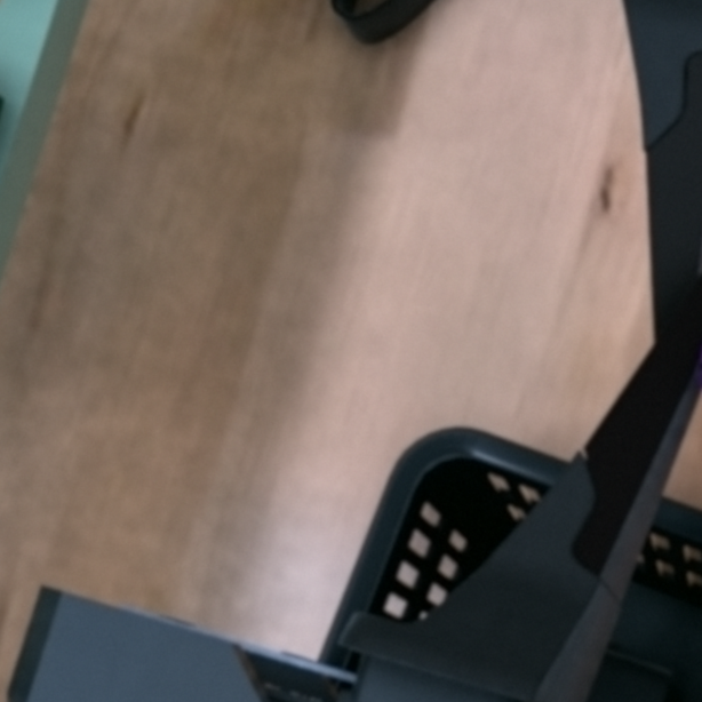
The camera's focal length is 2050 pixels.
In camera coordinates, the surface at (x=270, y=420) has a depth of 49 centimeters.
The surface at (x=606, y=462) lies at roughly 29 centimeters from the camera.
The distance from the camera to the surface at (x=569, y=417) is 47 centimeters.
